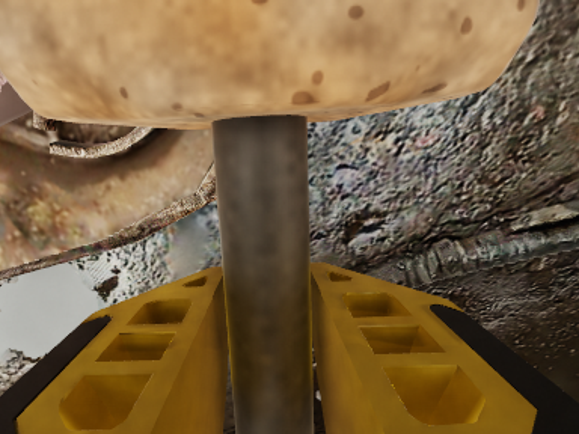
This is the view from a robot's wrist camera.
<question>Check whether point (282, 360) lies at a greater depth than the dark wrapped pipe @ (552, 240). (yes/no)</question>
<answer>no</answer>
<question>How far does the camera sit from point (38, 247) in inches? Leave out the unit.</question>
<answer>5.9</answer>
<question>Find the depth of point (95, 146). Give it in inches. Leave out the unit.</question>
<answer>5.0</answer>
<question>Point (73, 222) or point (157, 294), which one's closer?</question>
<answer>point (157, 294)</answer>
